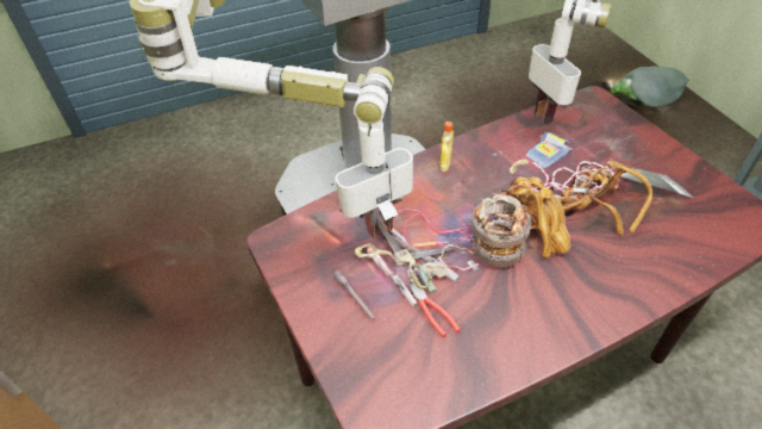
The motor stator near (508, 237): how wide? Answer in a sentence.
From the image, the width of the motor stator near (508, 237) is estimated at 0.13 m.
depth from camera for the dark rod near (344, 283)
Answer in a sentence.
The camera is separated from the dark rod near (344, 283) by 1.30 m.
